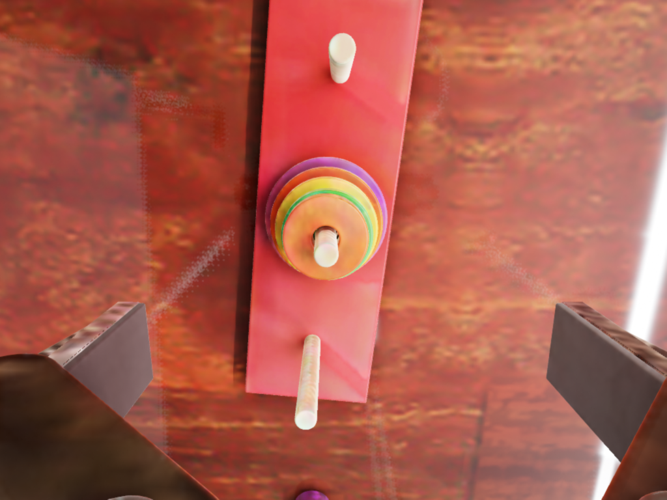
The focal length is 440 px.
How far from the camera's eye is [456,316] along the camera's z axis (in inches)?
8.58

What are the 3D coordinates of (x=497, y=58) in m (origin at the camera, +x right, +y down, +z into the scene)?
(0.070, -0.081, 0.188)

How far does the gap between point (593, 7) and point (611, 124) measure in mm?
49

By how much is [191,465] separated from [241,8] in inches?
8.94

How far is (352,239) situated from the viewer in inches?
6.09

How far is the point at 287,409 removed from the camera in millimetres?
231

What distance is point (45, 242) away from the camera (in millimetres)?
207

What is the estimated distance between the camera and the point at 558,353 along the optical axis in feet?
0.330

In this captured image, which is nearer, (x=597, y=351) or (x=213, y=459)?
(x=597, y=351)

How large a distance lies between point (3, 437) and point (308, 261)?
125mm

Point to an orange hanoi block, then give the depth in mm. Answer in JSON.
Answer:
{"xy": [350, 233], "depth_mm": 154}

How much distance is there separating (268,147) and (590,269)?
0.161 meters

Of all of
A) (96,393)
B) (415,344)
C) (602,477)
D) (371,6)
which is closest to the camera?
(96,393)

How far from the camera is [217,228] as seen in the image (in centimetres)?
20.6

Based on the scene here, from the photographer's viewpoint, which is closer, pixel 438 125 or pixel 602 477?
pixel 438 125

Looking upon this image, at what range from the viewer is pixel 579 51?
0.615 ft

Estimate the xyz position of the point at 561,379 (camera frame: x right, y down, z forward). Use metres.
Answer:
(0.051, 0.029, 0.099)

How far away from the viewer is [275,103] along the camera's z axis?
0.182 m
